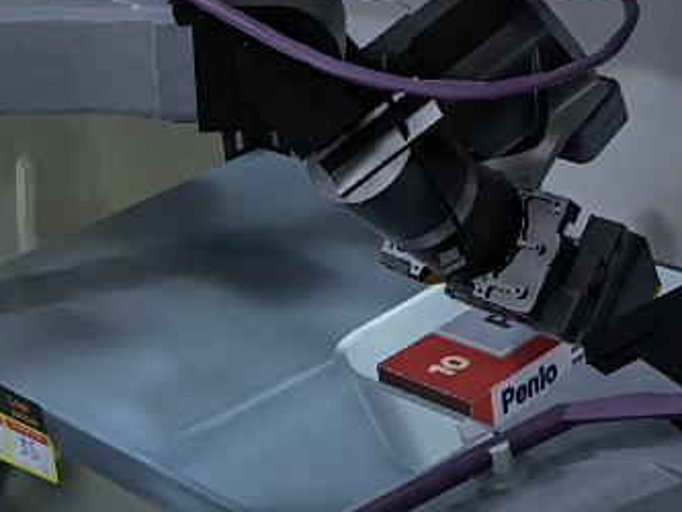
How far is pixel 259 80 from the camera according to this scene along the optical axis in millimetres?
700

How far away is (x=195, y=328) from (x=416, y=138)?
0.430 meters

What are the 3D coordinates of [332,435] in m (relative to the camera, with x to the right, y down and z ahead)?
(-0.005, 0.104, 0.975)

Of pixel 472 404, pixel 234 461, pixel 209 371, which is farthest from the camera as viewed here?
pixel 209 371

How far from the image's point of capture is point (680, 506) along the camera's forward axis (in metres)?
0.418

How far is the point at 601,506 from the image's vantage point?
414 mm

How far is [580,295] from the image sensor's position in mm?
788

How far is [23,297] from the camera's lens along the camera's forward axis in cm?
118.9

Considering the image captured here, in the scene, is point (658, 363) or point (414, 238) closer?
point (658, 363)

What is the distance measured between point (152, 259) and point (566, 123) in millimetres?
494

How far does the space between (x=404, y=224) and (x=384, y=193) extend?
0.030m

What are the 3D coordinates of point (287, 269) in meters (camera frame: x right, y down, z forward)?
(-0.038, 0.009, 1.185)

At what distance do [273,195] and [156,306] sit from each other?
0.193 m

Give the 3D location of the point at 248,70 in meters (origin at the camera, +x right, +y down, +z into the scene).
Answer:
(-0.039, -0.079, 0.698)

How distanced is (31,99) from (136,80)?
49 millimetres

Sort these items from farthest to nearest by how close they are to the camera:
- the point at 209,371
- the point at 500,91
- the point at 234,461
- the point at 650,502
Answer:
the point at 209,371, the point at 234,461, the point at 500,91, the point at 650,502

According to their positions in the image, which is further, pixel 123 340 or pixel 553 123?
pixel 123 340

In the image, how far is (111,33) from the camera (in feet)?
2.311

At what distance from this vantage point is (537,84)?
2.136 feet

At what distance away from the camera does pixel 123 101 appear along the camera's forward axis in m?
0.717

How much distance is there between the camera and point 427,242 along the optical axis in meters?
0.771

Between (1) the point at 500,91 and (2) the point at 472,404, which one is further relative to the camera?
(2) the point at 472,404

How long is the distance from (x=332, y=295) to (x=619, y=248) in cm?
36.4
